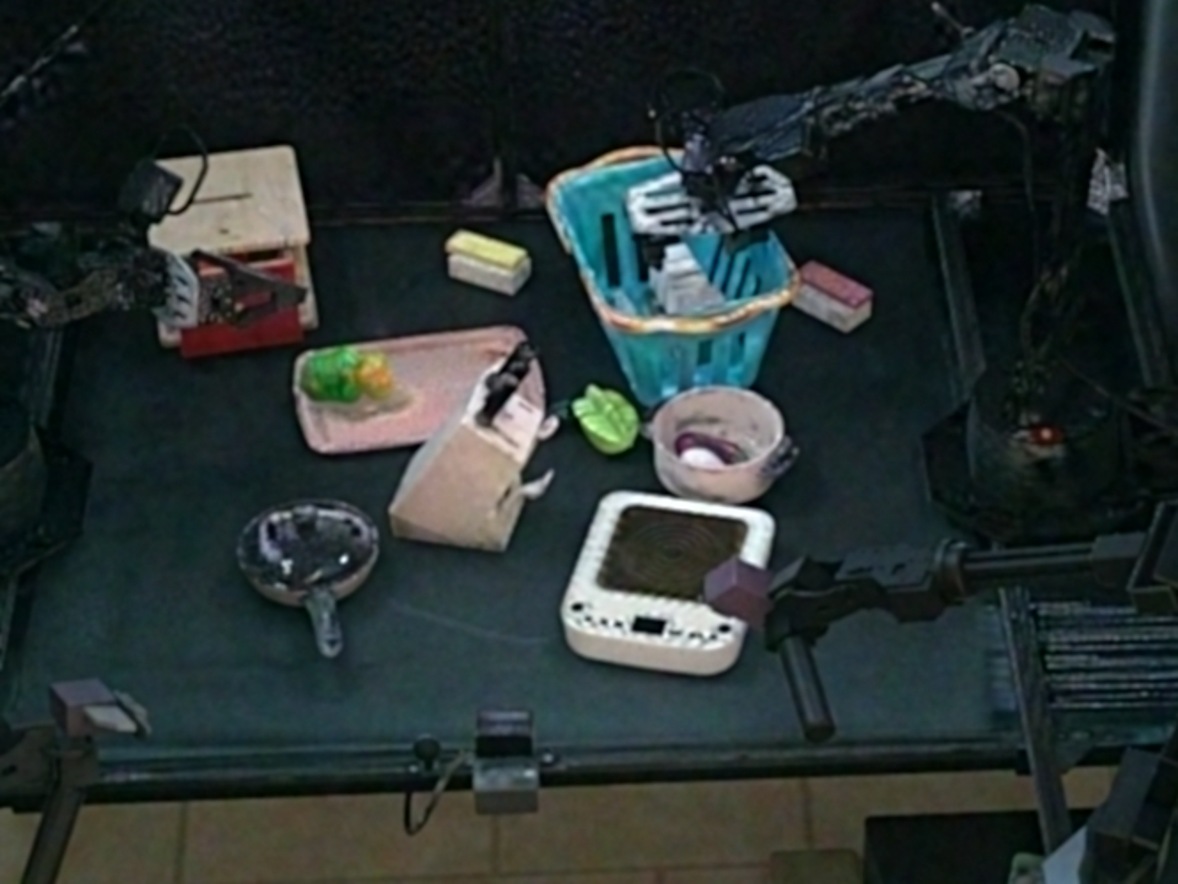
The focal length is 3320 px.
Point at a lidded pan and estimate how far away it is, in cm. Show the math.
Location: (316, 527)
Opposite edges: (239, 544), (377, 544)
Apparent span = 377 − 239 = 138 px
Real span ≈ 11.8 cm
Distance = focal length × real span ÷ apparent span = 3320 × 11.8 ÷ 138 = 283.9 cm
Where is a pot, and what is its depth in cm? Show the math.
Location: (739, 418)
Opposite edges: (659, 472), (777, 413)
Apparent span = √((777 − 659)² + (472 − 413)²) = 132 px
Real span ≈ 12.0 cm
Distance = focal length × real span ÷ apparent span = 3320 × 12.0 ÷ 132 = 301.8 cm
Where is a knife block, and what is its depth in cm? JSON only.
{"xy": [461, 454], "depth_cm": 282.5}
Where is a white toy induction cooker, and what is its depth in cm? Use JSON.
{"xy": [642, 576], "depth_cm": 280.4}
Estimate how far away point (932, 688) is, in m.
2.745
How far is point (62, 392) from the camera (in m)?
3.066
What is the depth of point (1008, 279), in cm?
318.5
